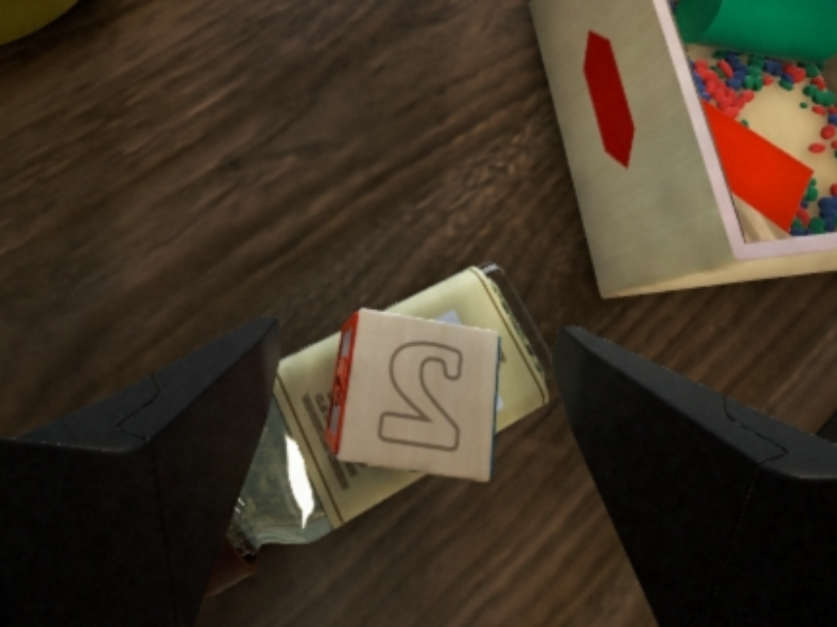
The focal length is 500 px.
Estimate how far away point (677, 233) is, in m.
0.148
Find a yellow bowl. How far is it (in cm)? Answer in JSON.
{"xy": [12, 0], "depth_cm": 15.2}
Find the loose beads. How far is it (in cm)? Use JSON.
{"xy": [785, 72], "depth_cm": 21.9}
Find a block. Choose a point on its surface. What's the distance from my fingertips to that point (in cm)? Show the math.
Where the fingertips would meet: pixel (416, 345), depth ≈ 11.0 cm
Block: pixel (405, 401), depth ≈ 9.8 cm
Forward = object depth - fingertip depth = 9.8 - 11.0 = -1.2 cm
Right of the fingertips ≈ -0.3 cm
Down from the fingertips ≈ 0.9 cm
Total distance = √(forward² + right² + down²) = √((-1.2)² + (-0.3)² + 0.9²) = 1.5 cm
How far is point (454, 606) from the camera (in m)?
0.155
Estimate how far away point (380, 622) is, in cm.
15.2
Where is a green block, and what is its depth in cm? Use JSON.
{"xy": [739, 12], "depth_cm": 19.4}
